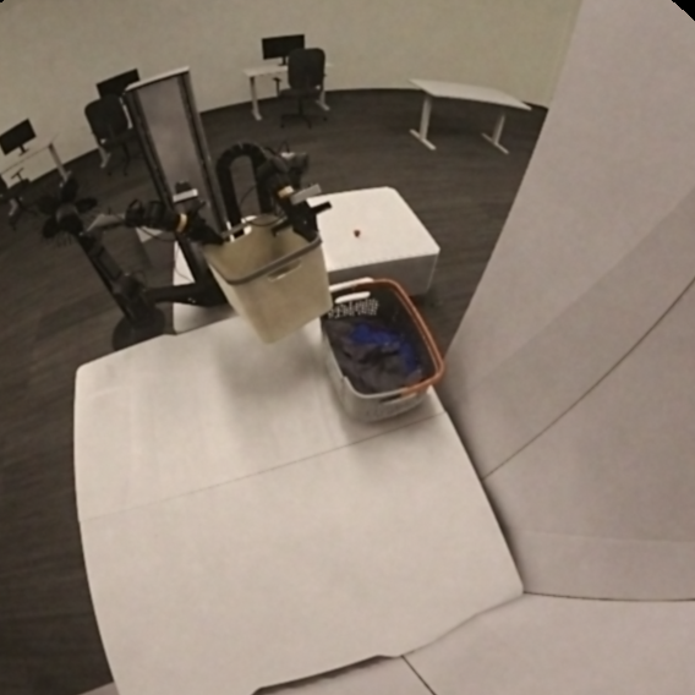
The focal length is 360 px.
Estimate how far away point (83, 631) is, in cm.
126.9
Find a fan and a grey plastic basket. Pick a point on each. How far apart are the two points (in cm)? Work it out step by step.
Fan: pixel (69, 217), depth ≈ 117.8 cm
Grey plastic basket: pixel (390, 299), depth ≈ 107.4 cm
Offset in the image plane ≈ 150.2 cm
Depth offset = 117.8 - 107.4 = 10.4 cm
Distance = √(offset in the image plane² + depth offset²) = √(150.2² + 10.4²) = 150.6 cm
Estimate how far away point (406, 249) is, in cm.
178.7
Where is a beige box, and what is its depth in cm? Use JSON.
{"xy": [299, 286], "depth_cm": 81.2}
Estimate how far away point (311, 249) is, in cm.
75.6
